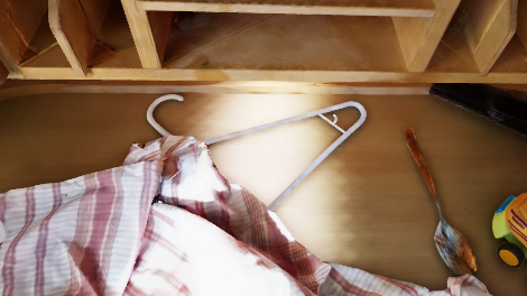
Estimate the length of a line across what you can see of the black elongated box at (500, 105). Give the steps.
Physical size ≈ 4.9 cm
Opposite edges: (494, 122), (507, 92)
Size in pixels = √((507 - 494)² + (122 - 92)²) = 33 px
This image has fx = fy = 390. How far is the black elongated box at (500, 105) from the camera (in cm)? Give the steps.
Depth = focal length × physical size / size in pixels = 390 × 4.9 / 33 = 57.9 cm
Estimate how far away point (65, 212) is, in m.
0.443
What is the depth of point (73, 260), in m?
0.417
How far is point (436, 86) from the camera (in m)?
0.578
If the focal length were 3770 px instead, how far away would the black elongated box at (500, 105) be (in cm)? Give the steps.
Depth = focal length × physical size / size in pixels = 3770 × 4.9 / 33 = 559.8 cm
